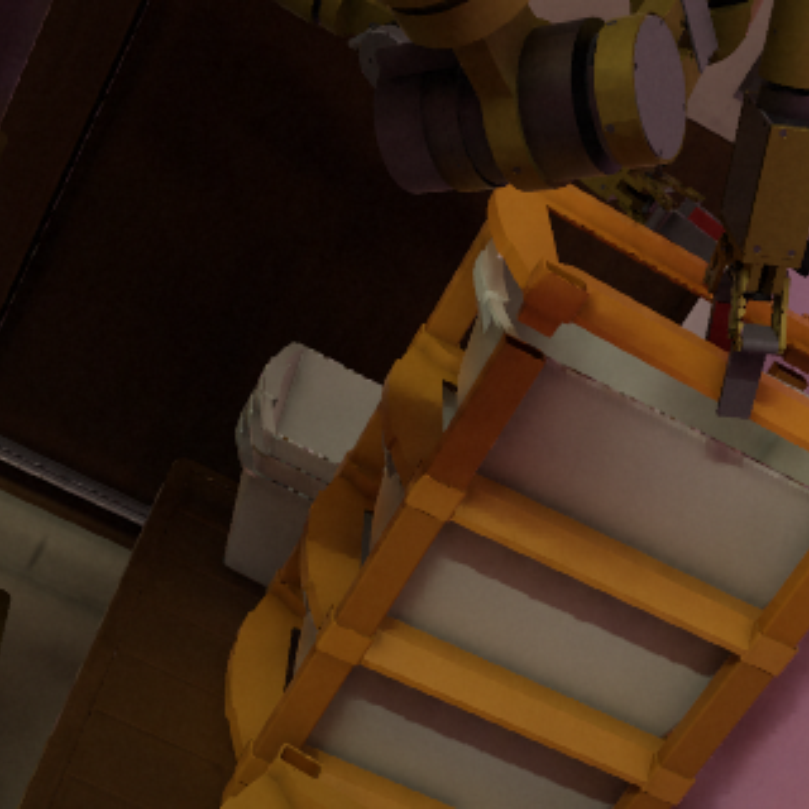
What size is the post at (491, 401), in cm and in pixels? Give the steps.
Physical span ≈ 11.7 cm
Edges: (443, 482), (527, 344)
Apparent span = √((527 - 443)² + (482 - 344)²) = 162 px
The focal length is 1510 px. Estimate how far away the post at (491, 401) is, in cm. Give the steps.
Depth = focal length · physical span / apparent span = 1510 · 11.7 / 162 = 109.1 cm
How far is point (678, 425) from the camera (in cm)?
110.2
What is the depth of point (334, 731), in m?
1.237
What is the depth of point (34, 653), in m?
1.933
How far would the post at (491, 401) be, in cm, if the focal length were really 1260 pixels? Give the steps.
Depth = focal length · physical span / apparent span = 1260 · 11.7 / 162 = 91.0 cm
